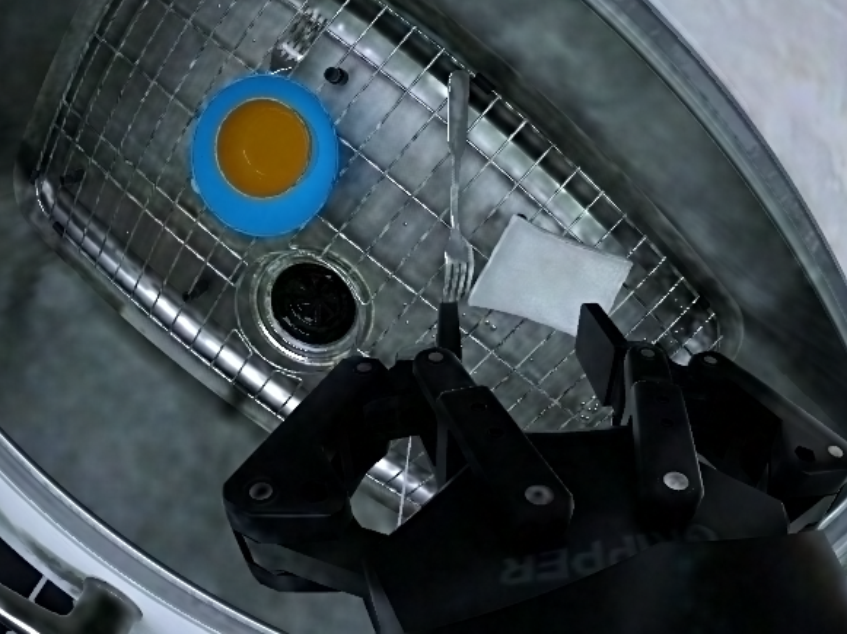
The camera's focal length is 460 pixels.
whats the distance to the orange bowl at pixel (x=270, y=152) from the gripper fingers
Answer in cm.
Approx. 25.6 cm.
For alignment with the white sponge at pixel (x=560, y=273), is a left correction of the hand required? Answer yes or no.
No.
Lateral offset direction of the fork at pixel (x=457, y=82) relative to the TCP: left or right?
Left.
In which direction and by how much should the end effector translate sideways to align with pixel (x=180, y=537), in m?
Left: 0.226 m.
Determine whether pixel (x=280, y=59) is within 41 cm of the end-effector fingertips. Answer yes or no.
Yes.
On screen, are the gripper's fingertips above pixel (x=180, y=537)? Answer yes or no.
Yes.
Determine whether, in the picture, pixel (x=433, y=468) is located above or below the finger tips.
Below.
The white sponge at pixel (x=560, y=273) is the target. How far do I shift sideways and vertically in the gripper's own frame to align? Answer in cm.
Right: 6.1 cm / down: 3.8 cm.
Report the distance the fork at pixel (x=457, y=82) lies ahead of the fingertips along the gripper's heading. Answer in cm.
Approx. 18.3 cm.
